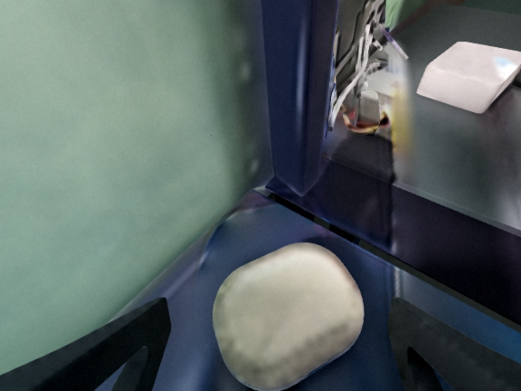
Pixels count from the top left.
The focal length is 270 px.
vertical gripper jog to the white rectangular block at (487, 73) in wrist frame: Up: 9.1 cm
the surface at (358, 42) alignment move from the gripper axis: Right: 6.7 cm and up: 11.9 cm
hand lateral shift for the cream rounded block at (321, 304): Right: 1.6 cm
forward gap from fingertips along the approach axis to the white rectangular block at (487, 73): 16.4 cm
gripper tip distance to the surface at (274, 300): 1.1 cm
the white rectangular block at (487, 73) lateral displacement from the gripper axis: Right: 16.5 cm
